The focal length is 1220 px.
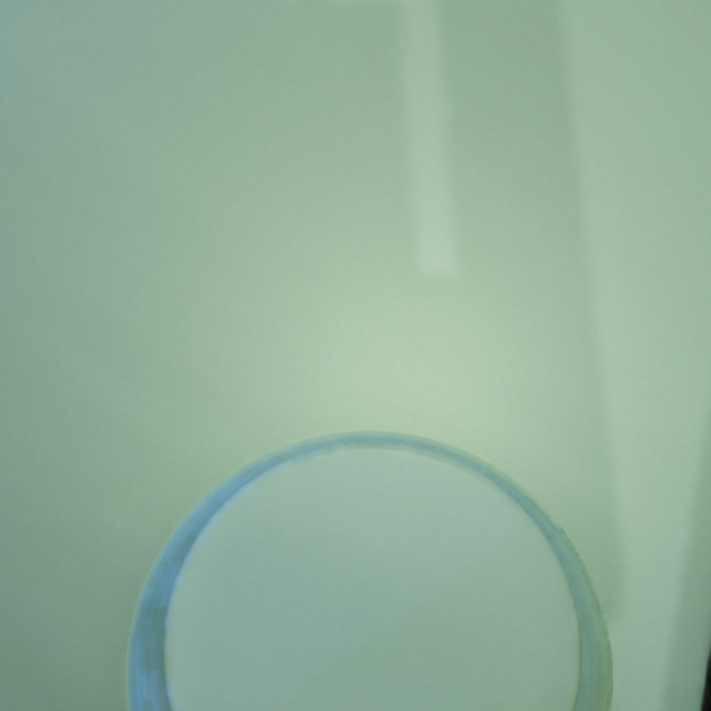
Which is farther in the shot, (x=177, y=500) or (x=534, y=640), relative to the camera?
(x=177, y=500)

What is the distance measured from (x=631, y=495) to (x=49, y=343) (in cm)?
10.9

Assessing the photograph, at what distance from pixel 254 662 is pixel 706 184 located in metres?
0.157

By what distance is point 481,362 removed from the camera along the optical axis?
22.3cm

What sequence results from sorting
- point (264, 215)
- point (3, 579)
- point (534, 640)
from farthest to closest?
point (264, 215), point (3, 579), point (534, 640)

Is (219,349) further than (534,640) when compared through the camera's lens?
Yes

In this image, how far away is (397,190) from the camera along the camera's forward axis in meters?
0.234

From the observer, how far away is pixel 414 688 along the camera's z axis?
0.364 ft

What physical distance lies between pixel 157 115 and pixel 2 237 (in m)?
0.038

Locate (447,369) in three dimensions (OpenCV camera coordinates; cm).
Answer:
(1.7, 0.3, 22.3)

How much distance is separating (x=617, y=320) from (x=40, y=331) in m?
0.106

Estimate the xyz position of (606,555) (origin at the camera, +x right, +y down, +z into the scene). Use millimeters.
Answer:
(44, 35, 212)

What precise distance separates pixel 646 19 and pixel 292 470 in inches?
6.41

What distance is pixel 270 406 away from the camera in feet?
0.723

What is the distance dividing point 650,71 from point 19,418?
0.452 ft

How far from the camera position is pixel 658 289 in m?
0.228

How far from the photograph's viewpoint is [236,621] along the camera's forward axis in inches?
4.44

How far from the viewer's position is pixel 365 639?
11.2 cm

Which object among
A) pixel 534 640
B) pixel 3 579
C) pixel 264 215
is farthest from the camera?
pixel 264 215

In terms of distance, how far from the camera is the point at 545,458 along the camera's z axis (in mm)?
217

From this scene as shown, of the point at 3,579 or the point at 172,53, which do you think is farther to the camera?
the point at 172,53

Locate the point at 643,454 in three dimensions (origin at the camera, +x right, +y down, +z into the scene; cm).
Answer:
(5.1, 1.8, 21.8)

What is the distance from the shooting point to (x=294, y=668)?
0.112 meters
